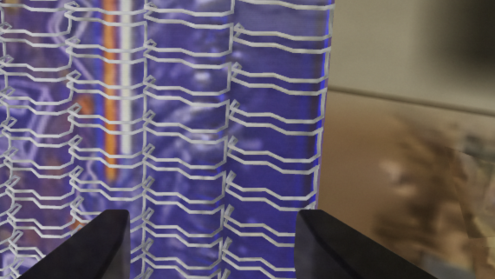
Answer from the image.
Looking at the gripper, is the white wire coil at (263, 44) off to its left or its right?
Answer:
right
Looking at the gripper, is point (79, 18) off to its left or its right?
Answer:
left
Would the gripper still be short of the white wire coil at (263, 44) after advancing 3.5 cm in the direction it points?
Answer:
no
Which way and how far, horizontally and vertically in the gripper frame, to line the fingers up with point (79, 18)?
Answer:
left 2.7 cm, then up 3.0 cm
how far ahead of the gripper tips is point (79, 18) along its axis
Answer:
roughly 4.3 cm
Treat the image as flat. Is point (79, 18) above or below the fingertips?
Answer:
above
